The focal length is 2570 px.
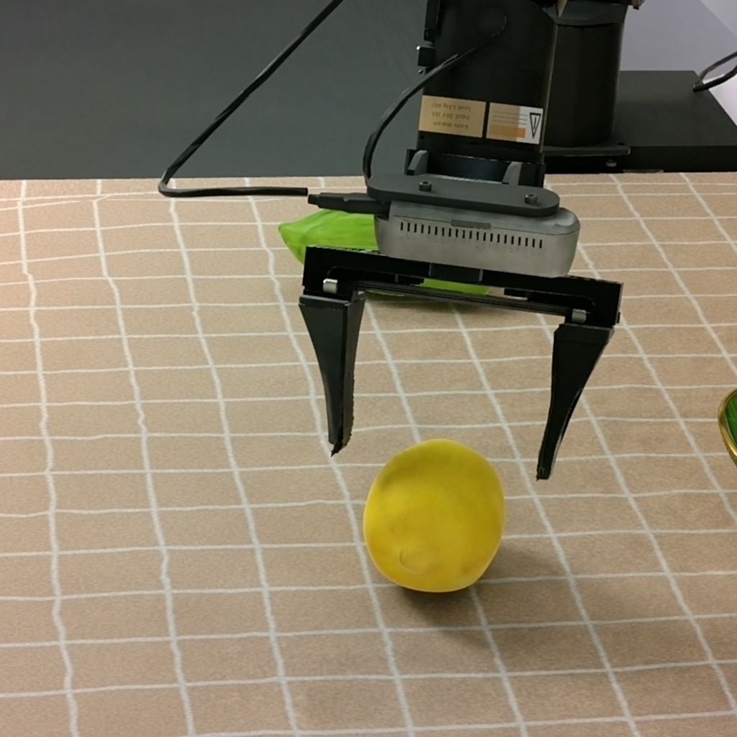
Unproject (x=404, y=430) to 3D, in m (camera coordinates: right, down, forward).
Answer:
(0.019, 0.032, 1.326)

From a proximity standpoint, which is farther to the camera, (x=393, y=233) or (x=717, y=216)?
(x=717, y=216)

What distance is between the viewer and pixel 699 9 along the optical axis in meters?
2.147

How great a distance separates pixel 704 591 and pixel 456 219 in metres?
0.239

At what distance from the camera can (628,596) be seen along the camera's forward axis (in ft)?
3.909

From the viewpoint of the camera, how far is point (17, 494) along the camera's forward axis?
125.0 cm

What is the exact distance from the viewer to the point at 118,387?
1.358 m

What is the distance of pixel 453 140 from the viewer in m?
1.136

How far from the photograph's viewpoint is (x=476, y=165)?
44.47 inches

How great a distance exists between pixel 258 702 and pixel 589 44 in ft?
2.227

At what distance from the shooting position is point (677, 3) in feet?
7.202

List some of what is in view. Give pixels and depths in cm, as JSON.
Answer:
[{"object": "yellow lemon", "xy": [441, 495], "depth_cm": 115.2}]

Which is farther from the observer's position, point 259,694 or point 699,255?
point 699,255

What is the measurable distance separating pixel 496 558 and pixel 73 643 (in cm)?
21.1

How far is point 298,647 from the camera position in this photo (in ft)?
3.730

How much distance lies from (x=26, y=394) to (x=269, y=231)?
10.31 inches

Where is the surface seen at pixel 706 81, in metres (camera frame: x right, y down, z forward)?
(0.245, -0.208, 1.869)

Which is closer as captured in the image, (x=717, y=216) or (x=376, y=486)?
(x=376, y=486)
